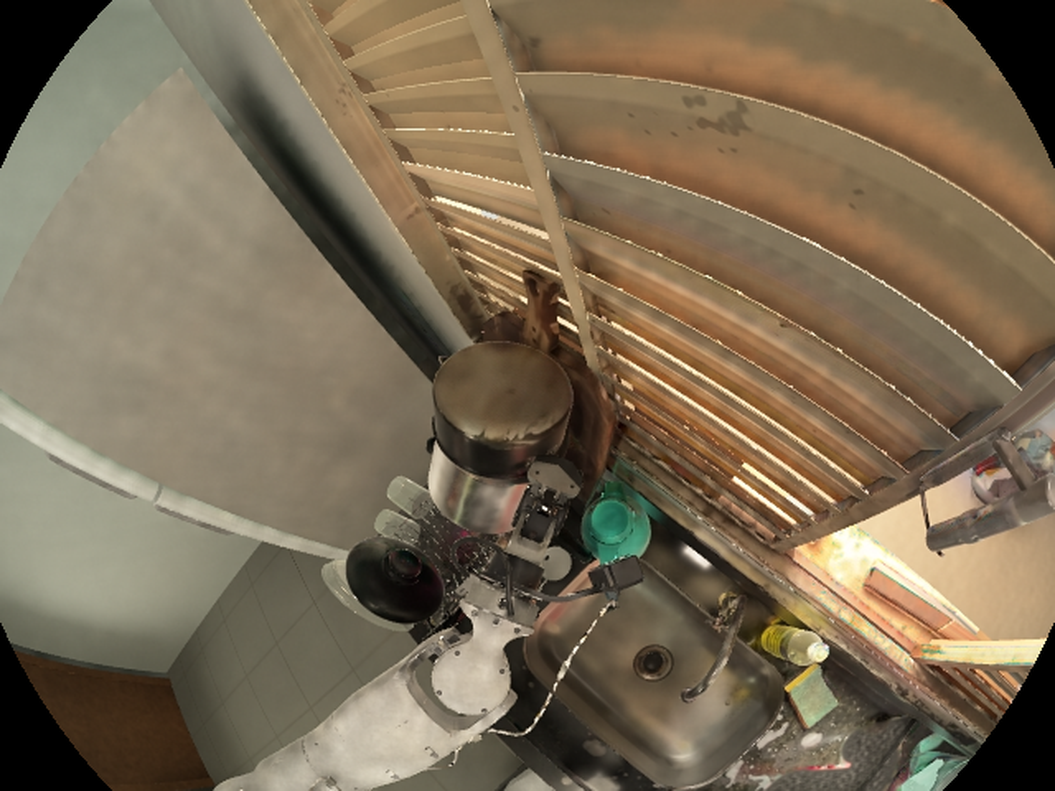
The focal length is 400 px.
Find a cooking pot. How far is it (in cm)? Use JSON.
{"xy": [488, 402], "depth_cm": 43.2}
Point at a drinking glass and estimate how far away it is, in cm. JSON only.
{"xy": [416, 495], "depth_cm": 73.6}
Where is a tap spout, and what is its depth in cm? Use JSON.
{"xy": [686, 697], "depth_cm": 37.1}
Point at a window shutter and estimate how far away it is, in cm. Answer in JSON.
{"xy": [882, 157], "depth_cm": 8.1}
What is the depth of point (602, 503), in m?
0.561
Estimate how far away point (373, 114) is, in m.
0.380
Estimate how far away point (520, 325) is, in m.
0.537
